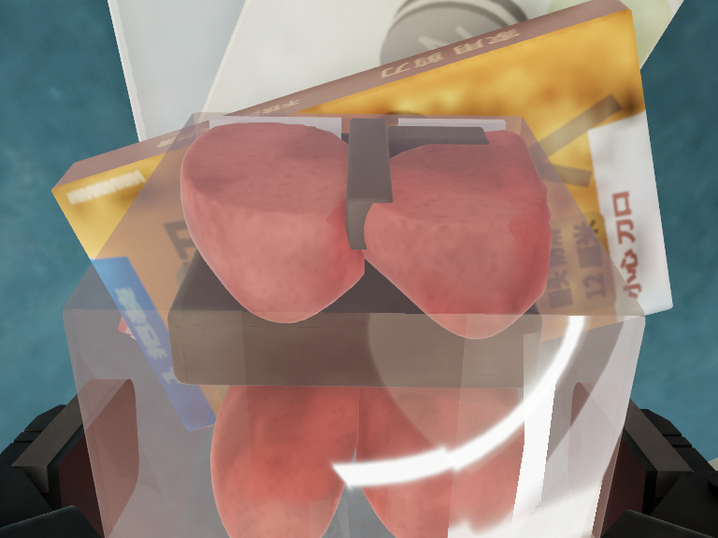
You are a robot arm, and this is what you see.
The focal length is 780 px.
[request] How far does the camera sit from point [63, 53]?
[reply] roughly 288 millimeters
[request] So which is further, point [210, 70] or point [93, 533]?
[reply] point [210, 70]
[request] Which is at a greater distance from the camera, point [108, 168] or point [717, 182]?
[reply] point [717, 182]
[request] Between point [63, 53] and point [108, 168], how far is it?
[reply] roughly 110 millimeters
[request] I want the depth gap: how far behind point [708, 503] is point [648, 302]?
[reply] roughly 126 millimeters
